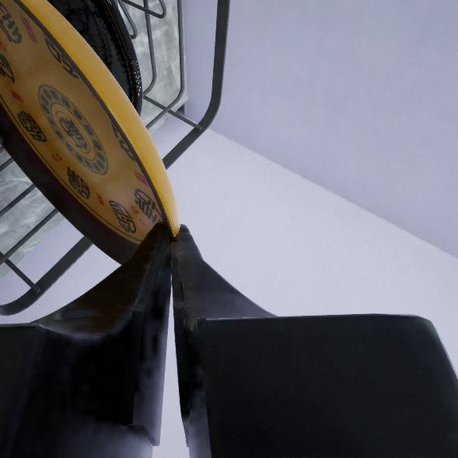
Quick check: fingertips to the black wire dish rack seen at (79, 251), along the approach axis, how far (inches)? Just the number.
2.4
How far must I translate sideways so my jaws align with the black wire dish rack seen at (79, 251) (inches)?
left: 3.0
